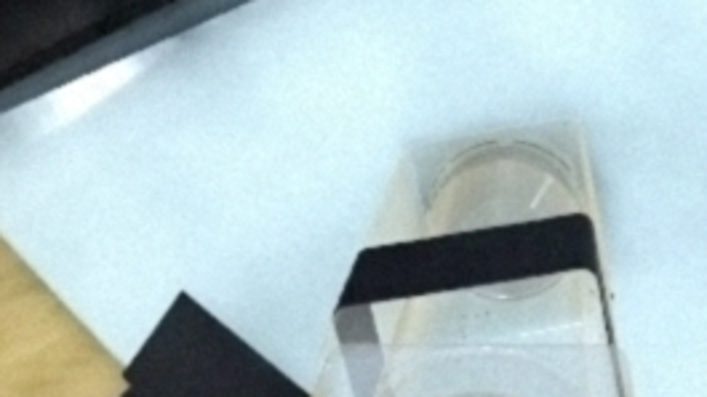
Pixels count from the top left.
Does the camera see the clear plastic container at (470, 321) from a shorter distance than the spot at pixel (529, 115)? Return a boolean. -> true
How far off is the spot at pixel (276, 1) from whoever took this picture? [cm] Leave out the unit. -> 27.1
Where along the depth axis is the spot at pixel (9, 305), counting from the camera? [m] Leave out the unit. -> 0.317
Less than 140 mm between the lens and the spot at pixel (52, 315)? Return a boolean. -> false
